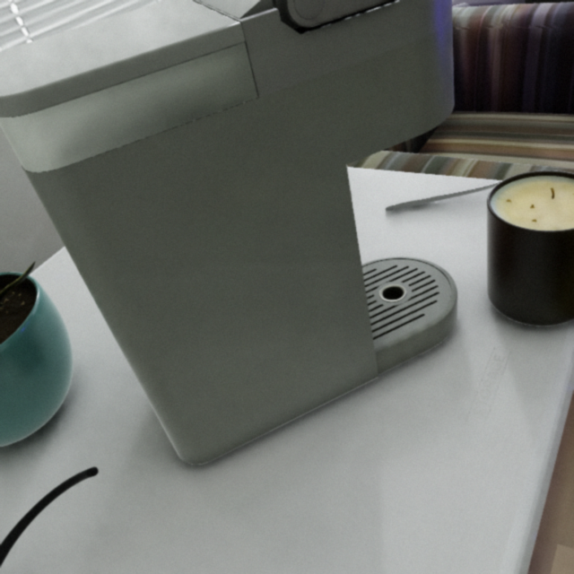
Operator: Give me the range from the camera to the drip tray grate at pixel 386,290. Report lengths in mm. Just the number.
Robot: 511
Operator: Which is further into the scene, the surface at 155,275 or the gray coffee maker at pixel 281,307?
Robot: gray coffee maker at pixel 281,307
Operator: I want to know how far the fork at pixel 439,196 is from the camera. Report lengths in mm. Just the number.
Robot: 636
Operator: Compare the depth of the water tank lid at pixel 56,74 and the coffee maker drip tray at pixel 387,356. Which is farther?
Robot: coffee maker drip tray
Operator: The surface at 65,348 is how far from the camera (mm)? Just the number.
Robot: 491
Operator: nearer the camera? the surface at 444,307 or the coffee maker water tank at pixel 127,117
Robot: coffee maker water tank at pixel 127,117
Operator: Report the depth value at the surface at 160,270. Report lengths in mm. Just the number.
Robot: 333
